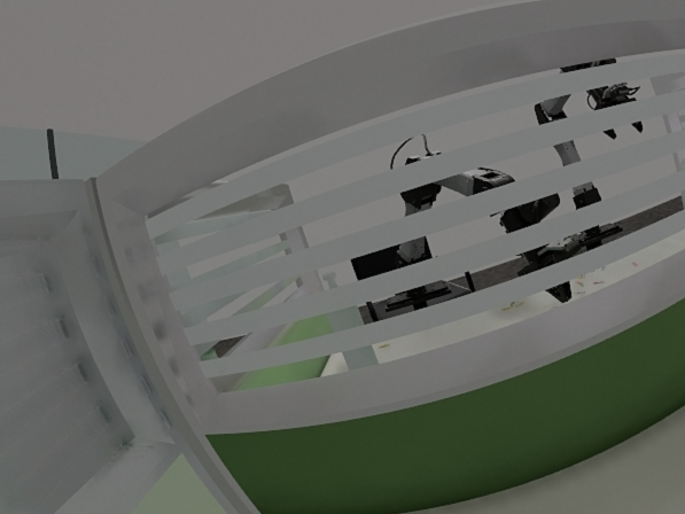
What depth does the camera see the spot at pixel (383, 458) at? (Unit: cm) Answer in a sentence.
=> The spot at pixel (383, 458) appears at a camera distance of 29.8 cm.
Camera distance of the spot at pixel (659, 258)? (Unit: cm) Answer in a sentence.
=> The range from the camera to the spot at pixel (659, 258) is 55.1 cm.
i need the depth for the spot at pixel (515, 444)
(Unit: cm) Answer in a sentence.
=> The range from the camera to the spot at pixel (515, 444) is 27.2 cm.
